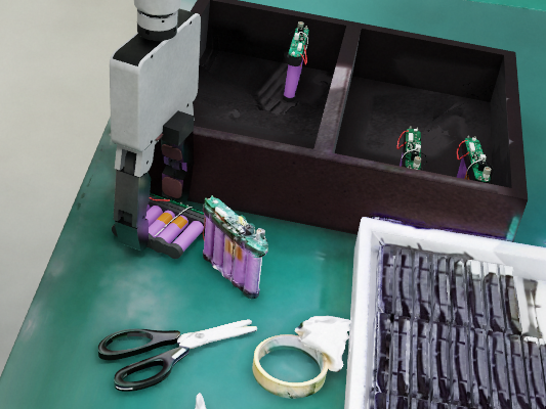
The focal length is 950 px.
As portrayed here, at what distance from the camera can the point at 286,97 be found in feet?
5.25

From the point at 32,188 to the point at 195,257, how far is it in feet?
4.78

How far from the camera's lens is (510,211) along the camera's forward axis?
4.243 feet

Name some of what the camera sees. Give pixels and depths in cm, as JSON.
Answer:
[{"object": "black-handled scissors", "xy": [183, 351], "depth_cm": 111.8}, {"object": "white cloth", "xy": [336, 328], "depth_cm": 115.2}, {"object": "pale yellow tape roll", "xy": [261, 349], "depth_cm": 112.7}, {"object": "purple battery pack", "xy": [227, 244], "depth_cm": 121.8}]

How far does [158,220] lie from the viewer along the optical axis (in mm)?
1298

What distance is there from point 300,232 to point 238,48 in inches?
19.58

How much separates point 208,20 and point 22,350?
790 mm

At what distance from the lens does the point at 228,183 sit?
1347 millimetres

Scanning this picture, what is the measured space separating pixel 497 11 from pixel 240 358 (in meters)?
1.24

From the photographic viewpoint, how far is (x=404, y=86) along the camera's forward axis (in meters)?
1.70

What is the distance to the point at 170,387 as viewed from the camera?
108.6cm

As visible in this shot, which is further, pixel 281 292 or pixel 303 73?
pixel 303 73

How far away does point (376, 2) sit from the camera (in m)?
2.04

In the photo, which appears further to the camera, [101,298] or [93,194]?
[93,194]

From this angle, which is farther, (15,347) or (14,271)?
(14,271)

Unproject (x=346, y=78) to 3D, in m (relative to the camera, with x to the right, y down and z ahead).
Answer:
(0.116, -0.199, 1.497)

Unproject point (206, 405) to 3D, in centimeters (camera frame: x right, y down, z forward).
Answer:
(-7.5, 22.6, 107.0)

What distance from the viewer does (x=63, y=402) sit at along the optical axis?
1.05 m
